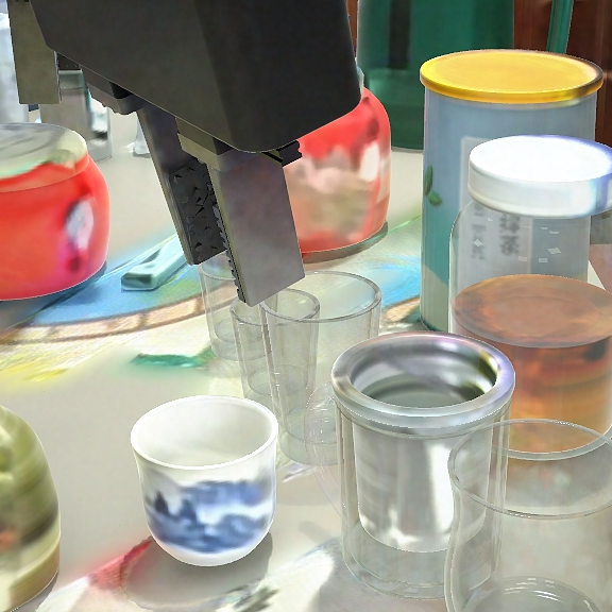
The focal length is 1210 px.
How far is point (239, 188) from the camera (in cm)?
38.9
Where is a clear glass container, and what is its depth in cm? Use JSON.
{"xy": [539, 542], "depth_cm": 42.7}
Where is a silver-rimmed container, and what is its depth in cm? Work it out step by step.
Pixel: (441, 397)
Endpoints: (331, 383), (515, 383)
Span in the image = 515 - 331 = 184 px
Physical span ≈ 7.4 cm
Distance from the camera = focal length × physical span / span in the image = 1210 × 7.4 / 184 = 48.7 cm
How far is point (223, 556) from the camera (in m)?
0.518
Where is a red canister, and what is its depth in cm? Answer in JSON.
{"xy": [40, 258], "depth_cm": 76.6}
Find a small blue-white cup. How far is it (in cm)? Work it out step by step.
Pixel: (188, 494)
Endpoints: (204, 395), (204, 566)
Span in the image = 566 - 395 = 171 px
Physical span ≈ 7.7 cm
Distance from the camera = focal length × physical span / span in the image = 1210 × 7.7 / 171 = 54.5 cm
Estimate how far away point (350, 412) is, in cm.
48.5
